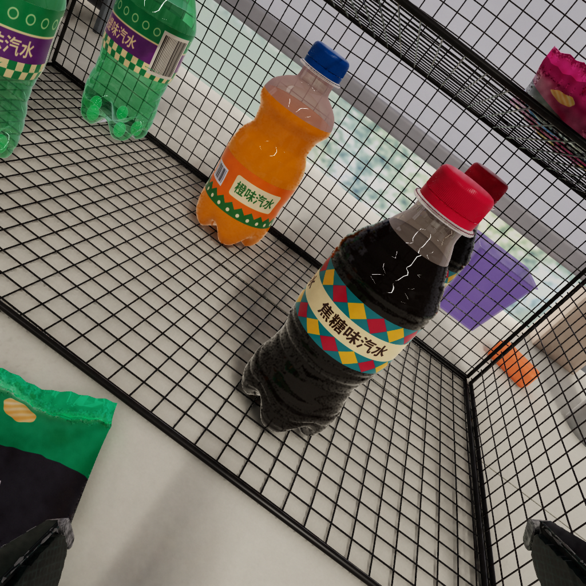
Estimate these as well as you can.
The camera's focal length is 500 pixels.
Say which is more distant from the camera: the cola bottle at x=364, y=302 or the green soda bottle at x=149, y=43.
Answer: The green soda bottle
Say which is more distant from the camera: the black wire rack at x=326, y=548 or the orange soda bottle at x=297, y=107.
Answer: The orange soda bottle
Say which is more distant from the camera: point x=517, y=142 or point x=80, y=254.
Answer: Point x=517, y=142
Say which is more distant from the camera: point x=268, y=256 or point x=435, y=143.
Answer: Point x=435, y=143
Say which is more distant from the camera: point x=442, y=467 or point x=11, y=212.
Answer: Point x=442, y=467
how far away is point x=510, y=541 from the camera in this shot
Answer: Roughly 31.5 cm
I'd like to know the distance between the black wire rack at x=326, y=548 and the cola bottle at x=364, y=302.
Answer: Roughly 11.4 cm
